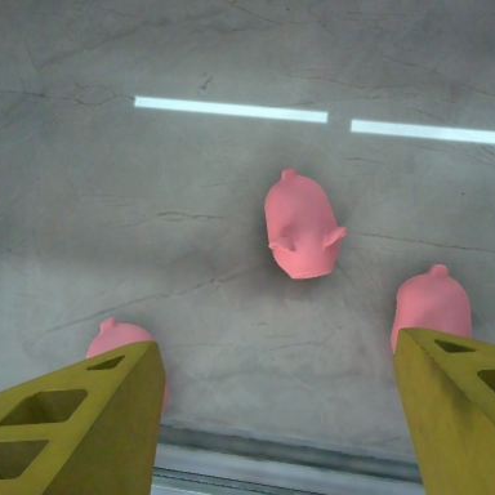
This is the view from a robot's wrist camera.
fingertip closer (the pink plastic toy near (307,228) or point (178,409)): pink plastic toy near (307,228)
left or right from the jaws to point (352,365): right
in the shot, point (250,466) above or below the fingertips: below
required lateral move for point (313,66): right
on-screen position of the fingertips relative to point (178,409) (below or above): above
